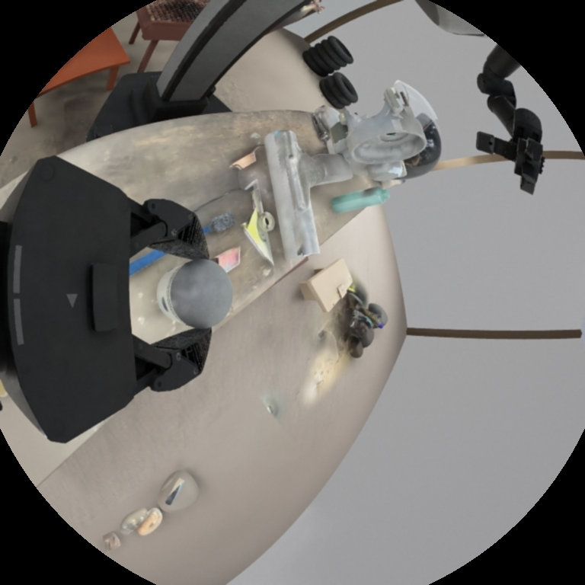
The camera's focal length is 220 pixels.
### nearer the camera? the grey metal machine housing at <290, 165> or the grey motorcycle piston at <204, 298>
The grey motorcycle piston

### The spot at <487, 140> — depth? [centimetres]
26.8 cm

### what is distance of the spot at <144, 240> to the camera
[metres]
0.091 m

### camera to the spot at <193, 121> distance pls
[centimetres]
21.7 cm

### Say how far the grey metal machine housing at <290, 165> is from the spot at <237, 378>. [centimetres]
99.7 cm

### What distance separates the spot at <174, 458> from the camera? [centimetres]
72.9 cm

